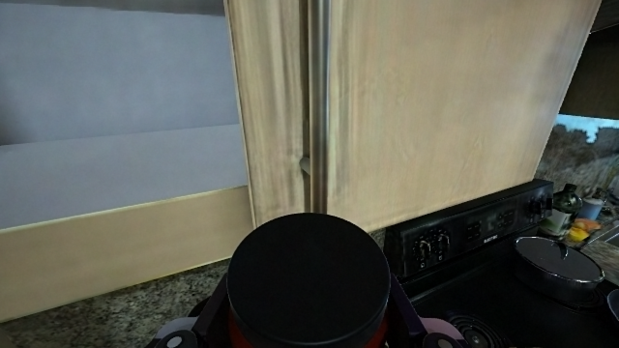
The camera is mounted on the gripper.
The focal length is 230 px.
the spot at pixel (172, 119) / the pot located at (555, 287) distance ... 1.148 metres
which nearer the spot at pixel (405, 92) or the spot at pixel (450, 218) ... the spot at pixel (405, 92)
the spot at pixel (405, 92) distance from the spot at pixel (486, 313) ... 0.859 metres
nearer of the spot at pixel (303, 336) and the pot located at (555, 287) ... the spot at pixel (303, 336)
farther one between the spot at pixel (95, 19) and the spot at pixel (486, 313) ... the spot at pixel (486, 313)
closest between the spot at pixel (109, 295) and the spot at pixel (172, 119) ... the spot at pixel (172, 119)
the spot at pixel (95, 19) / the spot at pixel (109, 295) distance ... 0.476 metres
